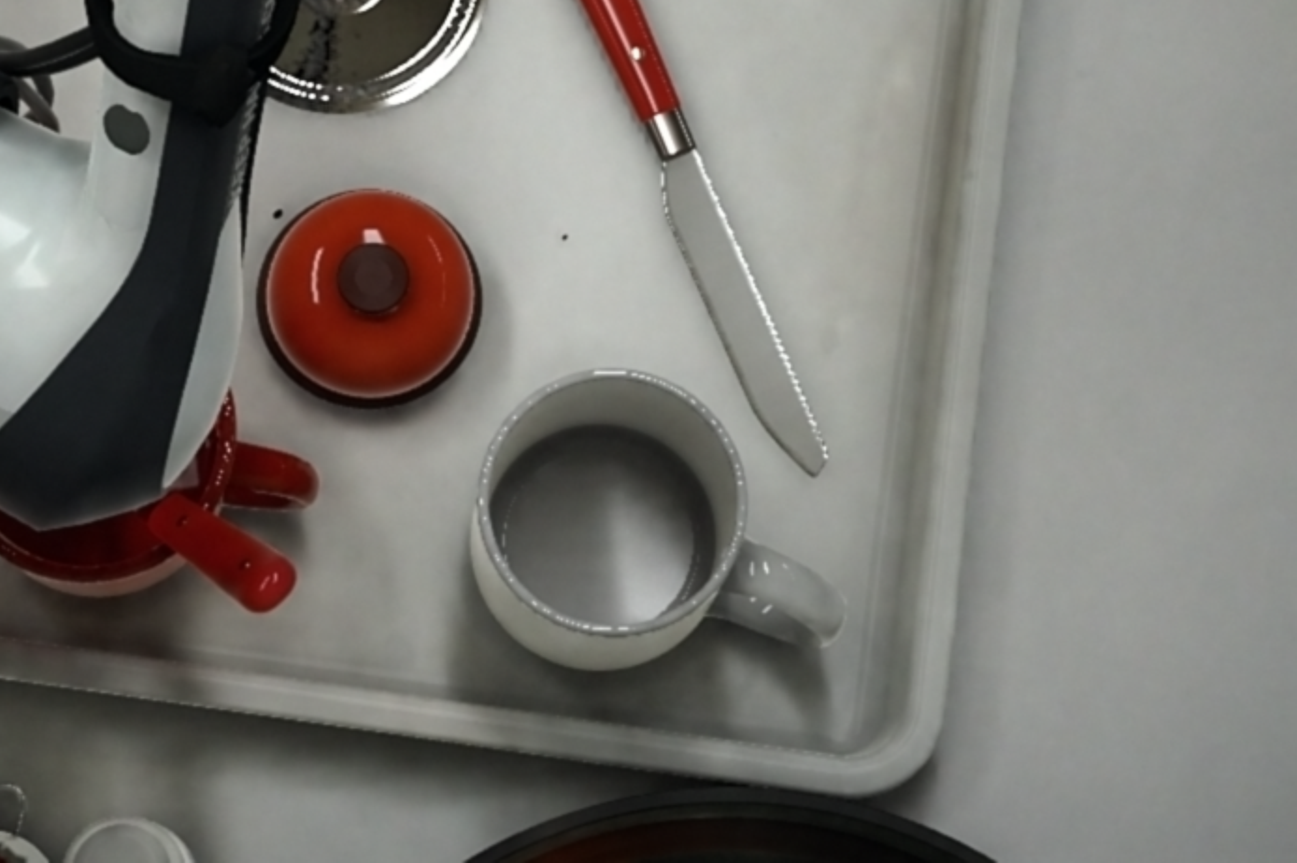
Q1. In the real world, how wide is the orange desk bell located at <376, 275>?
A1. 0.2 feet.

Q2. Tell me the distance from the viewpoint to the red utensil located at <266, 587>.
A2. 5.4 feet.

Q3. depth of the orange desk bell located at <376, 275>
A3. 5.8 feet.

